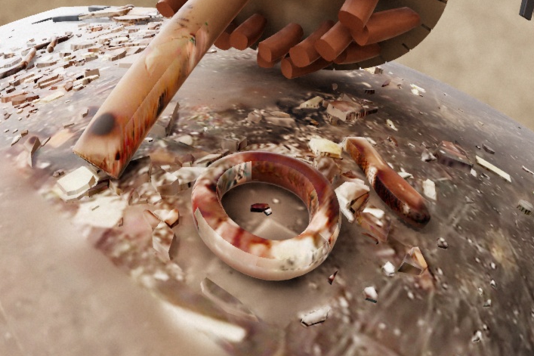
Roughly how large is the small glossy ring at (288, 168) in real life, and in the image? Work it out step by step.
Actual span ≈ 3.5 cm
Opposite edges: (192, 215), (341, 215)
Span in pixels = 341 - 192 = 149 px
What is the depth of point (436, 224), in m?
0.086
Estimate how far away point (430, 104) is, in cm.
16.0
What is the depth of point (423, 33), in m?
0.101
